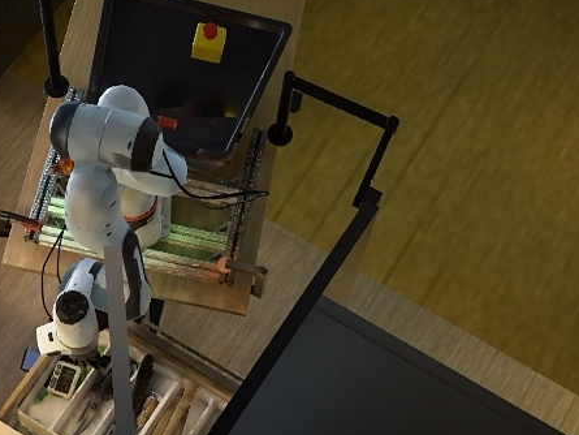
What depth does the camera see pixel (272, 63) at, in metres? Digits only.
3.22
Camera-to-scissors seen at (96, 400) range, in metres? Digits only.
3.16
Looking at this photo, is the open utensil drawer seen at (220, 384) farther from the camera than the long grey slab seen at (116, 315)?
yes
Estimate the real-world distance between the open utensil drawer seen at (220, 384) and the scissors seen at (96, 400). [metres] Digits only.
0.30
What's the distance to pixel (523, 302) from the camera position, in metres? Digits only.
4.22
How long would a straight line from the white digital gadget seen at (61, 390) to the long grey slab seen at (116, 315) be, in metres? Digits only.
1.79
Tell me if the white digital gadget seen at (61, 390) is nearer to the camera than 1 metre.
no
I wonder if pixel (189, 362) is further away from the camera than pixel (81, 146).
yes
